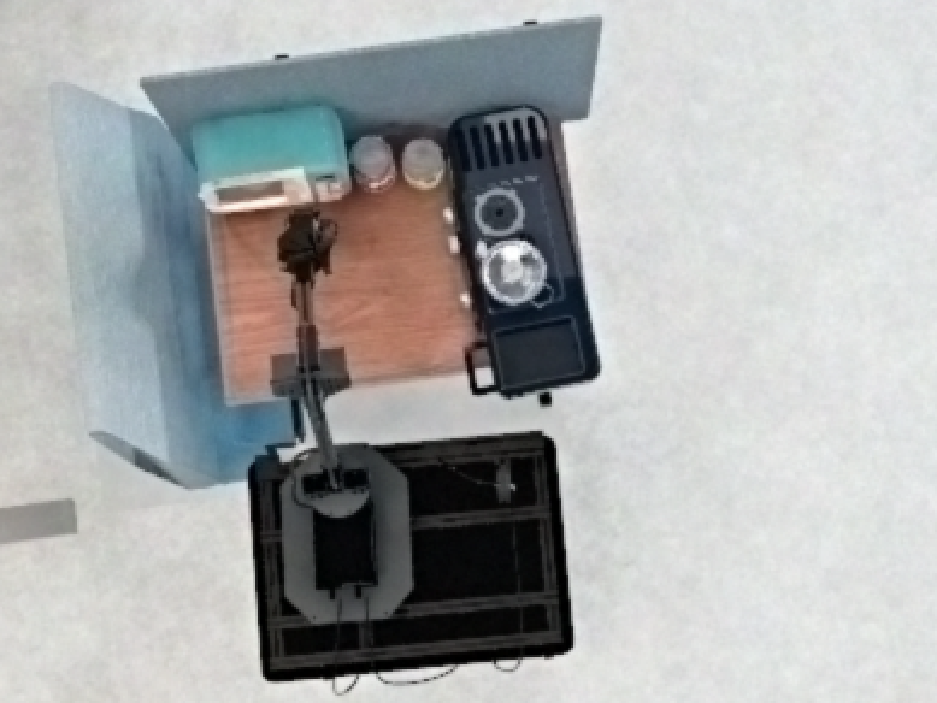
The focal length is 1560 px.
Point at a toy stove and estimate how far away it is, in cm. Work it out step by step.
Location: (523, 167)
Endpoints: (482, 110), (539, 394)
Apparent size = sqrt((539 - 482)**2 + (394 - 110)**2) = 290 px
True size ~ 46.7 cm
Distance from the camera = focal length * true size / apparent size = 1560 * 46.7 / 290 = 251.2 cm
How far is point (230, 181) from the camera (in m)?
2.356
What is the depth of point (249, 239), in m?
2.496
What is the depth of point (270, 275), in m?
2.491
